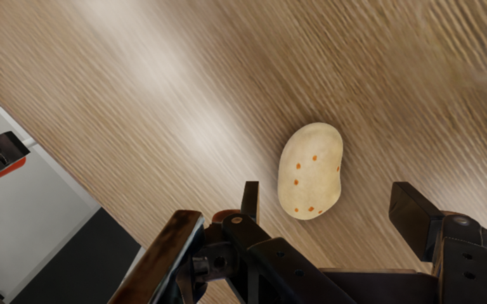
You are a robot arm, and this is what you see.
Which direction, left or right, aligns the end effector with the point at (x=270, y=159)? Return JSON.
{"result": "left"}
How far forward along the approach axis does the point at (x=270, y=159) sit relative to the gripper's fingertips in cm? A rough figure will do. Return JSON.
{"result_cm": 4}
To point the jaws dead-on at the point at (x=274, y=68), how much should they move horizontally and vertically in the gripper's own frame in cm? A rough figure will do. Return JSON. Count left and up as positive.
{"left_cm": 3, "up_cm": 6}
how far is the point at (x=336, y=192) off the gripper line vertically in the hand cam
Measure in cm. A rough figure will do. Return JSON. Count up as positive.
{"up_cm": -1}
so is the point at (x=336, y=192) left of the tool tip or what
Return JSON.
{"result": false}
